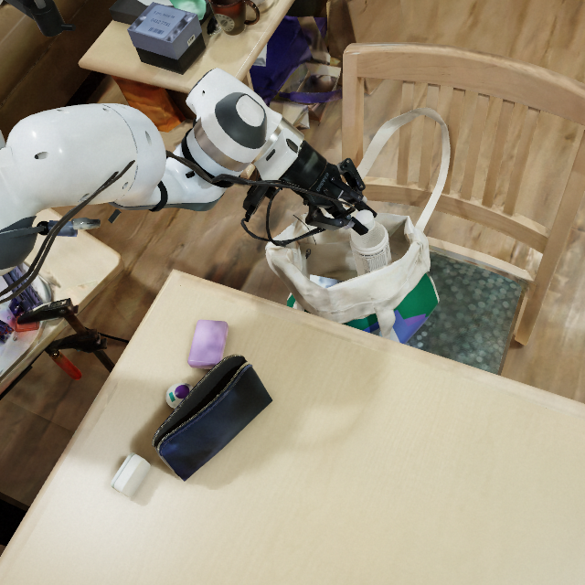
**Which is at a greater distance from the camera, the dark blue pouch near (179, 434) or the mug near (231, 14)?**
the mug

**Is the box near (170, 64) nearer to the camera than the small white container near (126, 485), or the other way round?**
the small white container

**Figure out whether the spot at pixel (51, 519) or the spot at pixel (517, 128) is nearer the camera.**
the spot at pixel (51, 519)

